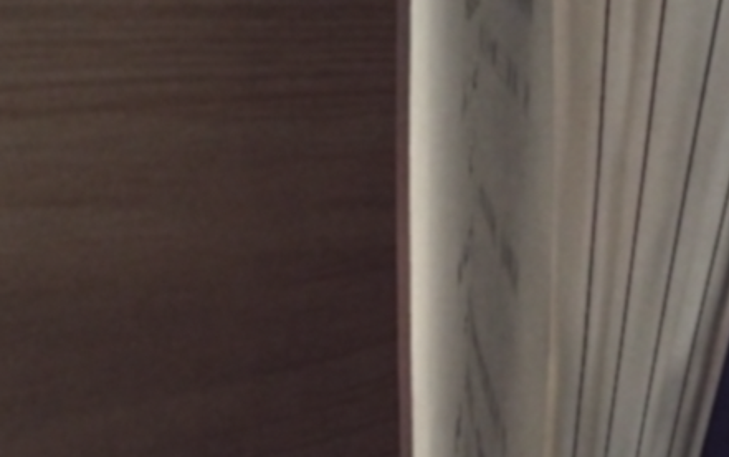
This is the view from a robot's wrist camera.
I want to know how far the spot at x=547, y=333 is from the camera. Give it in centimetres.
~8.3 cm
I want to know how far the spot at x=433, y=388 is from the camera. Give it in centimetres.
~9.0 cm
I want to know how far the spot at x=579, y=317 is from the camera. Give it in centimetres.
~8.1 cm
